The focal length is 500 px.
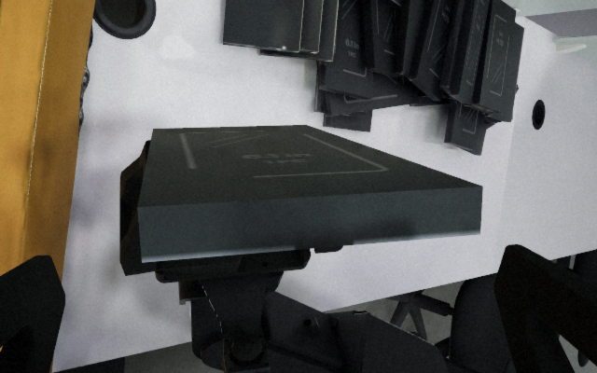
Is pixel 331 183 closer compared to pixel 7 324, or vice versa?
pixel 7 324

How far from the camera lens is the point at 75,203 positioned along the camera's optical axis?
517 millimetres

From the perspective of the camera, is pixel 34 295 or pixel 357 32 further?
pixel 357 32

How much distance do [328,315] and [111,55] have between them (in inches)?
14.09

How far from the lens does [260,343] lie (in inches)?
11.67

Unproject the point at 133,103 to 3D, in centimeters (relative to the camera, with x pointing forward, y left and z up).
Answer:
(54.5, 17.9, 9.0)

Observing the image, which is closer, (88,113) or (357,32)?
(88,113)

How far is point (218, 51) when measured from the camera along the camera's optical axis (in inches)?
23.96

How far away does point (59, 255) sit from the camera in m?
0.443

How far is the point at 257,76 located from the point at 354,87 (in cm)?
13.5

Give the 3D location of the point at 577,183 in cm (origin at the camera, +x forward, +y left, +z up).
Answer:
(149.3, -83.1, 1.0)

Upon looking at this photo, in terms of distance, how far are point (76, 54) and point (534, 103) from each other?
1.119 metres

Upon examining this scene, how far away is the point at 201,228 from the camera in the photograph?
12.3 cm

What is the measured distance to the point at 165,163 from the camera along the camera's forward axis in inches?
6.93

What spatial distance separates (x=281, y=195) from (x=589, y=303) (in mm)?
72

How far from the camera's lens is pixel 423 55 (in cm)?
72.7

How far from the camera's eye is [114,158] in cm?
53.9
